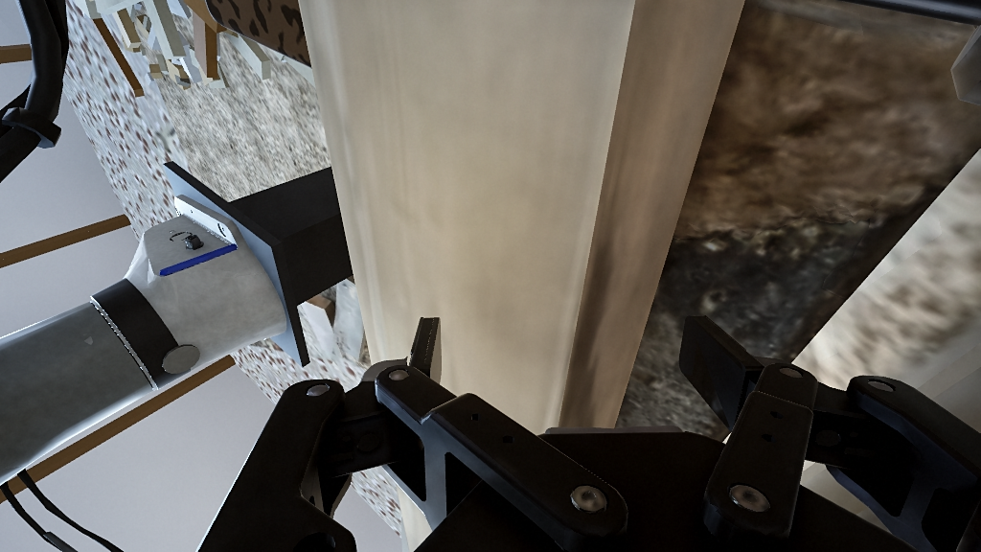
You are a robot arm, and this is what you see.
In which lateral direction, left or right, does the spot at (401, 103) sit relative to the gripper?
left
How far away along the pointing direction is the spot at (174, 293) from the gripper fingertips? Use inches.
about 10.7 in
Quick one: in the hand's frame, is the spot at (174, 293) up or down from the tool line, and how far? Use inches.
down: 3.4 in
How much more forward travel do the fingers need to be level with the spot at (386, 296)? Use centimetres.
about 6.8 cm
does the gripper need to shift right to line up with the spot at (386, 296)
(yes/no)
no
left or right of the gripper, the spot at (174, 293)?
left
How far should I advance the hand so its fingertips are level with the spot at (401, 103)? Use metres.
about 0.012 m
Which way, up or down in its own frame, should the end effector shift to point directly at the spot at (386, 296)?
down
